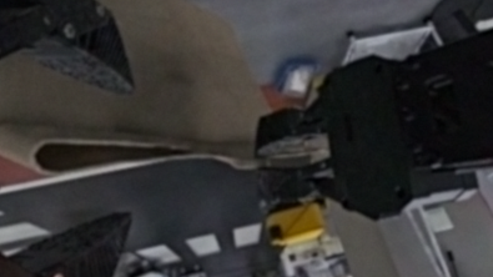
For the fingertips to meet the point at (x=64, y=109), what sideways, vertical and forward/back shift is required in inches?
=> left: 3.5; up: 1.4; forward: 2.3
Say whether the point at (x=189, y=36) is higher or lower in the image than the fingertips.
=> higher
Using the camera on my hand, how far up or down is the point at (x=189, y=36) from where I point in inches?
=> up: 6.4
